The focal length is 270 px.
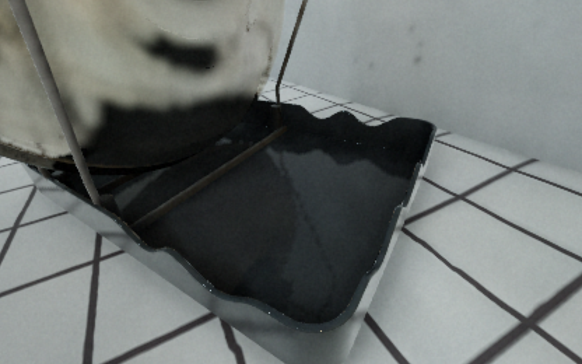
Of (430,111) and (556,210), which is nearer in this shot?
(556,210)

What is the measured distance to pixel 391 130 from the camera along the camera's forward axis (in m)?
0.167

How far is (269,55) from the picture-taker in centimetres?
16.5

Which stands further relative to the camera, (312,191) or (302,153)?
(302,153)

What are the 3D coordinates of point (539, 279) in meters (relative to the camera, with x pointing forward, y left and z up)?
(0.096, -0.081, -0.032)

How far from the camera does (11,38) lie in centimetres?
7.4

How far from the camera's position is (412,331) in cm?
8.2

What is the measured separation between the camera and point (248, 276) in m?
0.096

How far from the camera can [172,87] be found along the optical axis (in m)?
0.116

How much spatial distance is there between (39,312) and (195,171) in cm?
9.3

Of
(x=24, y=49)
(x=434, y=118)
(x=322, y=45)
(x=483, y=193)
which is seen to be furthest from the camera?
(x=322, y=45)

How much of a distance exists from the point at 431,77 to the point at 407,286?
154 millimetres

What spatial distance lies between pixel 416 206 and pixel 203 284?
0.099m

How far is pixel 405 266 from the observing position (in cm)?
10.2

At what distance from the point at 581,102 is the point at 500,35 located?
0.164ft

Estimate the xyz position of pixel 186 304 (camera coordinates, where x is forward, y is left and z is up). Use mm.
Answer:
(90, 36, -42)

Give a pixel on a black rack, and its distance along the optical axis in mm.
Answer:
[293,212], 125 mm

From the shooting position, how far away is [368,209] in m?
0.125
